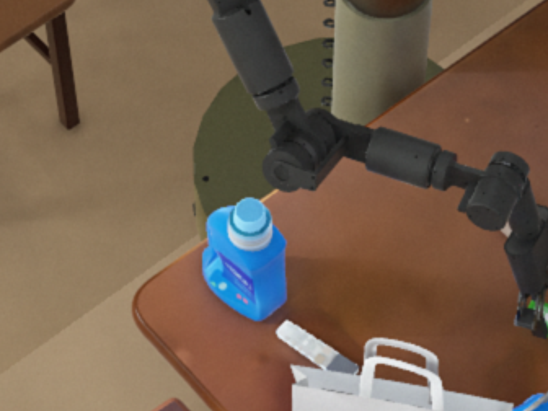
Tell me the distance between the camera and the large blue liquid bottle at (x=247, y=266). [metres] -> 3.34 m
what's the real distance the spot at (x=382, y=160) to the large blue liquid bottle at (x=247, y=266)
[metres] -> 0.29 m
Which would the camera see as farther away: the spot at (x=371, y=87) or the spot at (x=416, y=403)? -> the spot at (x=371, y=87)
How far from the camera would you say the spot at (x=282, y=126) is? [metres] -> 3.17 m
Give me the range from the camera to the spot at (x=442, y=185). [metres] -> 3.17 m
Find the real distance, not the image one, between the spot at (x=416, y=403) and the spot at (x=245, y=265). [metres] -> 0.40 m
